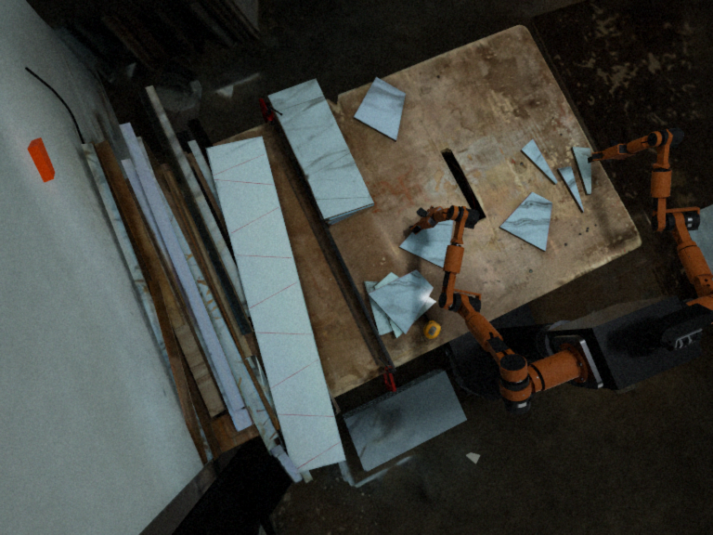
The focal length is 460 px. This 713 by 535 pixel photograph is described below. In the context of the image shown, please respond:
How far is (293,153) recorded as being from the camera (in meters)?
1.90

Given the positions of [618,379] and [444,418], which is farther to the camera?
[444,418]

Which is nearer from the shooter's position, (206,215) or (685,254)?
(685,254)

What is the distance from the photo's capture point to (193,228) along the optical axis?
6.028 feet

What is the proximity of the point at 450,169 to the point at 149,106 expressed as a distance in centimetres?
128.1

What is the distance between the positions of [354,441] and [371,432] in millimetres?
104

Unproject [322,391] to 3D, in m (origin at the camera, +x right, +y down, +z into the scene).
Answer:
(-0.128, 0.469, 1.755)

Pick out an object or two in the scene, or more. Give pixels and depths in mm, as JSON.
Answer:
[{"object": "black metal fence", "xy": [349, 279], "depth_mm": 1816}]

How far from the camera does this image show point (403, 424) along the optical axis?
2.48m

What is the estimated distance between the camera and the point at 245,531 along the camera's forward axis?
7.961 ft

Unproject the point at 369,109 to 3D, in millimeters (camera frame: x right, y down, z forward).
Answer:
(54, -677, 1983)

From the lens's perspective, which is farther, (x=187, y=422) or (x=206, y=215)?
(x=206, y=215)

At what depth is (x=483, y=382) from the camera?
232.6 cm

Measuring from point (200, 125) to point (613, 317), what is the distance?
1.67 m

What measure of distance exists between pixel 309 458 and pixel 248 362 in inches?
16.50

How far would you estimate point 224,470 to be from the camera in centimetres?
253.1

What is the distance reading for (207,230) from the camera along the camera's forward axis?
71.99 inches

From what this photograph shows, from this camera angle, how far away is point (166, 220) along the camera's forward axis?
1820 mm
